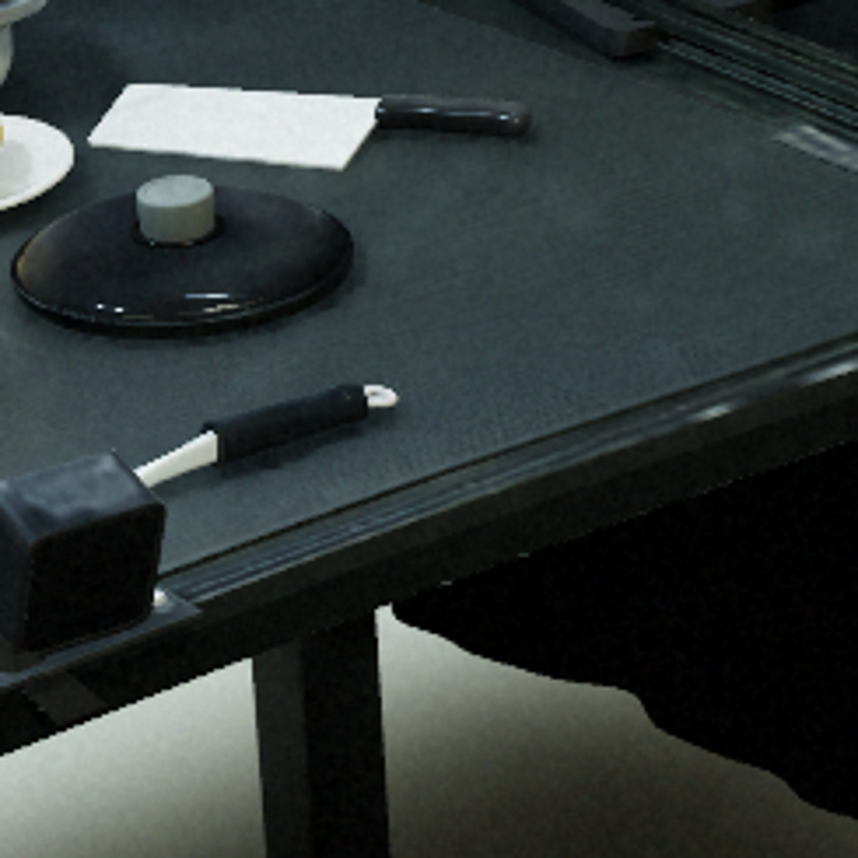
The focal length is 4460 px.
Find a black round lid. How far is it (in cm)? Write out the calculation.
Pixel: (138, 257)
Edges: (14, 257), (353, 257)
Size in the image = 353 - 14 = 339 px
True size ~ 11.7 cm
Distance = focal length * true size / size in the image = 4460 * 11.7 / 339 = 153.9 cm
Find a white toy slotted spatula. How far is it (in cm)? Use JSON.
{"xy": [344, 404], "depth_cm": 140.3}
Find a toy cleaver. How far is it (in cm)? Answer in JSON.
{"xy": [190, 120], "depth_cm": 164.1}
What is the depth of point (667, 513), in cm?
218.1
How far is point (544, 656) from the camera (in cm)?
230.1
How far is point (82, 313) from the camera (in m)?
1.490
